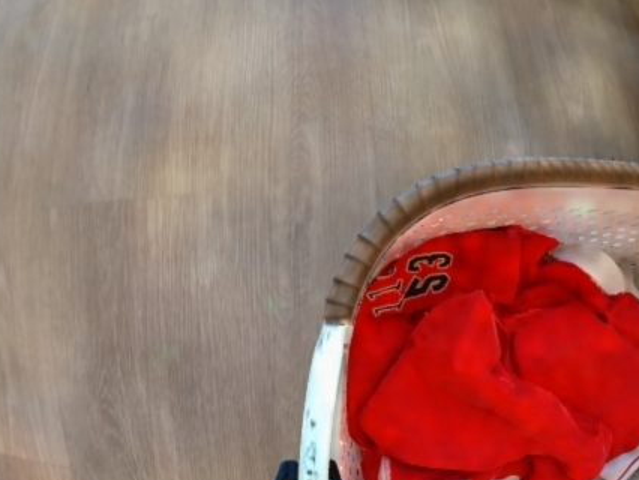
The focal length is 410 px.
Gripper needs to go left or right to reach the red clothing at (546, 396)? Answer: Right.
Going 0.1 metres along the direction the fingers point: short of the red clothing at (546, 396) still? Answer yes or no. Answer: No.
